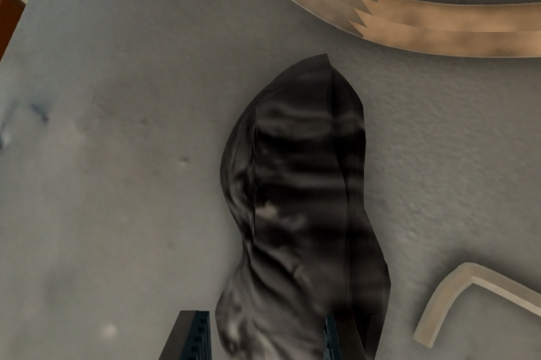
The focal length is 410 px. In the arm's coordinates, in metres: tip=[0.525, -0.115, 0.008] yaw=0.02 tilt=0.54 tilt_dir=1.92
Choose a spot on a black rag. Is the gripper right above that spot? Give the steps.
Black rag: at (307, 224)
Where the gripper would land: (275, 337)
Error right in the picture ≈ 0.013 m
Error up in the picture ≈ 0.037 m
Picture right, in the arm's axes = (cos(yaw), sin(yaw)) = (cos(0.02), sin(0.02)) = (1.000, 0.020)
Picture up, in the arm's axes = (-sin(yaw), cos(yaw)) = (-0.020, 1.000)
Move = error right × picture right + error up × picture up = 0.013 × (1.000, 0.020) + 0.037 × (-0.020, 1.000) = (0.012, 0.037) m
Target = tip + move = (0.525, -0.115) + (0.012, 0.037) = (0.537, -0.078) m
Length of the move = √(0.012² + 0.037²) = 0.039 m
Lined up (within 0.02 m)? 0.039 ≥ 0.02, so no
